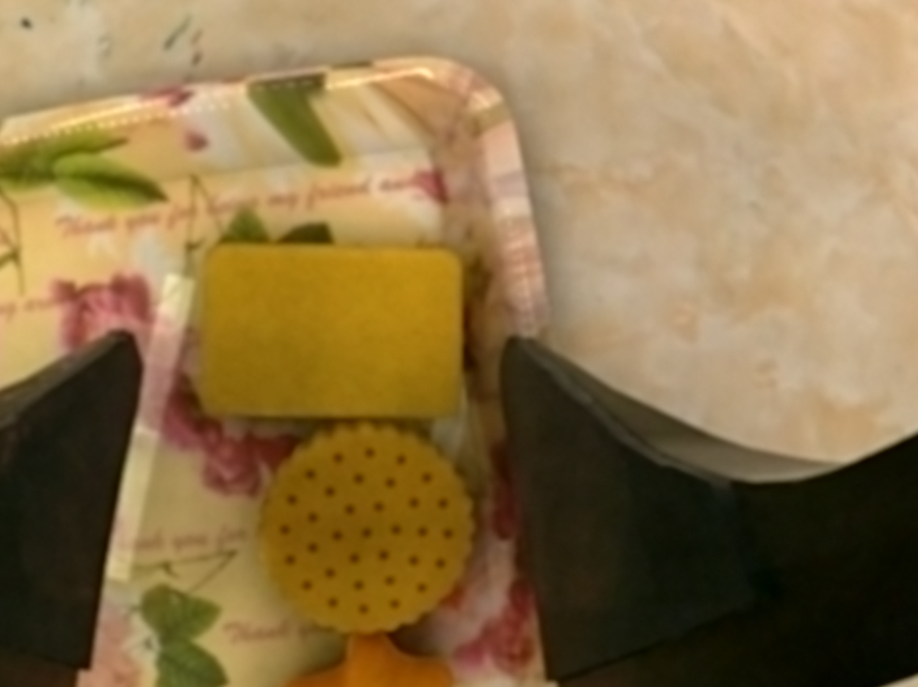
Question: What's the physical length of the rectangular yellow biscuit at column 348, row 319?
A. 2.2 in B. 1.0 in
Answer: A

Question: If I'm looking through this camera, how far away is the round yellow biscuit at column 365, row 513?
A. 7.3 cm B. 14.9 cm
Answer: B

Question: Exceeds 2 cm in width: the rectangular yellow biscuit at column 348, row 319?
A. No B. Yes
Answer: B

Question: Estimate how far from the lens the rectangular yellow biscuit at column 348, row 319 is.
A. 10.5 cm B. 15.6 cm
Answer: B

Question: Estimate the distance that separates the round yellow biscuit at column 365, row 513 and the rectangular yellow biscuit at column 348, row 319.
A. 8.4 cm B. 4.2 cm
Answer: B

